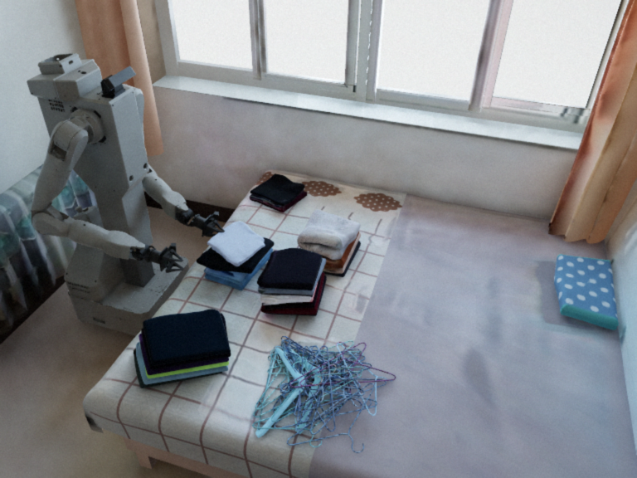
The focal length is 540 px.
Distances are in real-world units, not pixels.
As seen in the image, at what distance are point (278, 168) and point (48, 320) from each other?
1.639 m

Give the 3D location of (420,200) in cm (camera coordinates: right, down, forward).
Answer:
(61.1, -23.2, 326.8)

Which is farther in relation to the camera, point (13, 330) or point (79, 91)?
point (13, 330)

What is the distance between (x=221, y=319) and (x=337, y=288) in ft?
2.025

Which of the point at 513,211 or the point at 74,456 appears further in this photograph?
the point at 513,211

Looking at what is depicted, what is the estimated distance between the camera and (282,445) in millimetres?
1959

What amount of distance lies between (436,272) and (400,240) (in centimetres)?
29.8

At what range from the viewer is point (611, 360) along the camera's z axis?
2313 mm

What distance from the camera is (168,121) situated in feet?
11.691

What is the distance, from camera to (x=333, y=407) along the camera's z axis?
2.092 meters

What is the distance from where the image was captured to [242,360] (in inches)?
89.41

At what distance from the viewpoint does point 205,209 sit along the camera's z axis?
3.911 meters

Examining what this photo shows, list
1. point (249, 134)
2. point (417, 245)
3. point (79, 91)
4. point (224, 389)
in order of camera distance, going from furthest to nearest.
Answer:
point (249, 134)
point (417, 245)
point (79, 91)
point (224, 389)

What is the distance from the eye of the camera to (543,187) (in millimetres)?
3027

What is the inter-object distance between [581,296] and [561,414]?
0.645 m

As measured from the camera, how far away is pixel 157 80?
3479 millimetres

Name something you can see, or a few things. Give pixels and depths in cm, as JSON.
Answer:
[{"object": "black shirt", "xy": [288, 188], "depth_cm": 324.0}]

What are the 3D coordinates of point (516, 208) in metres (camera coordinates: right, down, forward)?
(1.149, -0.176, 3.155)
